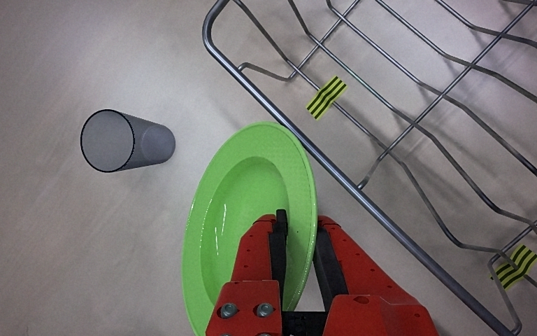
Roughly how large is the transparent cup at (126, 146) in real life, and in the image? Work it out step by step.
Physical size ≈ 7.1 cm
Edges: (81, 132), (168, 159)
Size in pixels = √((168 − 81)² + (159 − 132)²) = 91 px
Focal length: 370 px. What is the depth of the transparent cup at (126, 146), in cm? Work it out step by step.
Distance = focal length × physical size / size in pixels = 370 × 7.1 / 91 = 28.9 cm
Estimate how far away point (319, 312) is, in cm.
11.3
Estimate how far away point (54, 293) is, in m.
0.37
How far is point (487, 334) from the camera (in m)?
0.27
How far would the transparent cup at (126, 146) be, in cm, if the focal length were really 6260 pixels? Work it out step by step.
Distance = focal length × physical size / size in pixels = 6260 × 7.1 / 91 = 488.4 cm
